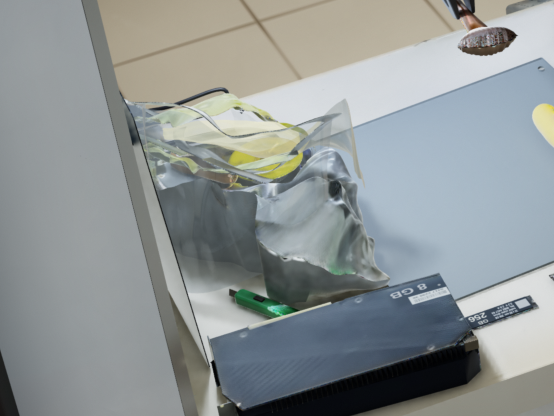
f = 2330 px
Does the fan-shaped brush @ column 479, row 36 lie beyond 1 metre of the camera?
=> yes
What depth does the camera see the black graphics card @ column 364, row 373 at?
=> 2.20 metres
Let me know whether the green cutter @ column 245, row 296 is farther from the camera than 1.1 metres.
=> yes
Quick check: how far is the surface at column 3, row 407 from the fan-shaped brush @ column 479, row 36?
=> 0.71 metres
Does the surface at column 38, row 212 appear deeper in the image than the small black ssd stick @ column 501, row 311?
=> no
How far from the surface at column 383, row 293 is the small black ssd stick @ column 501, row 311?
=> 0.12 metres
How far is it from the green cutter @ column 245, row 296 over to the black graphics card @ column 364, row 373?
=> 0.23 metres
